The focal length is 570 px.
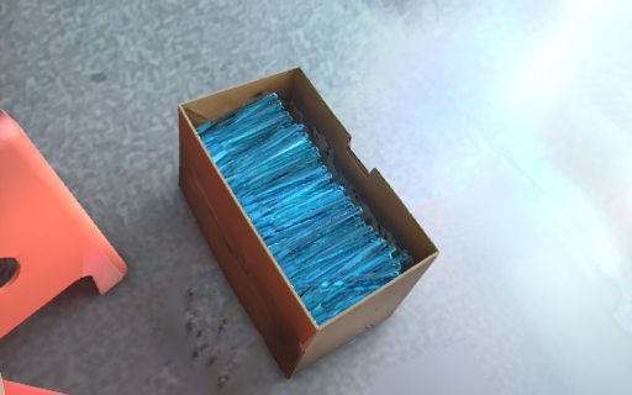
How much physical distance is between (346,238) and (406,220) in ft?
0.263

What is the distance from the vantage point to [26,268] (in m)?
0.629

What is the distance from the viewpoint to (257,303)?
744mm

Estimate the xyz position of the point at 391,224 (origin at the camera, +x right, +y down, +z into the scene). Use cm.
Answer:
(10.0, 3.5, 74.9)

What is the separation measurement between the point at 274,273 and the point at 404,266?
0.612 ft

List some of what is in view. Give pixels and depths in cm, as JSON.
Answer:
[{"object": "blue plastic strip", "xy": [268, 127], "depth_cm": 80.9}]

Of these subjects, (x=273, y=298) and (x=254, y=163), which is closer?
(x=273, y=298)

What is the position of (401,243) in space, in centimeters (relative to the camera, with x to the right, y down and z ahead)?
(11.2, 6.1, 74.2)

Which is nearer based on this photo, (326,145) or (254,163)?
(254,163)

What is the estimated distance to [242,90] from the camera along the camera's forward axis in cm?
80.8

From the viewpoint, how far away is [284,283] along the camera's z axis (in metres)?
0.652

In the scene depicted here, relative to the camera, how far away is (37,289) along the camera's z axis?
0.661m

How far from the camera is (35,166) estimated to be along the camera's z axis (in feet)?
1.858

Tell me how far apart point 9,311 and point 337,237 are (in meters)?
0.393

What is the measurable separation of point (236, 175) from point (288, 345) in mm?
227

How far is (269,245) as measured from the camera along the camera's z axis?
2.409 ft

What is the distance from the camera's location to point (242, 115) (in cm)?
81.0

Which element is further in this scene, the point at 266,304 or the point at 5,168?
the point at 266,304
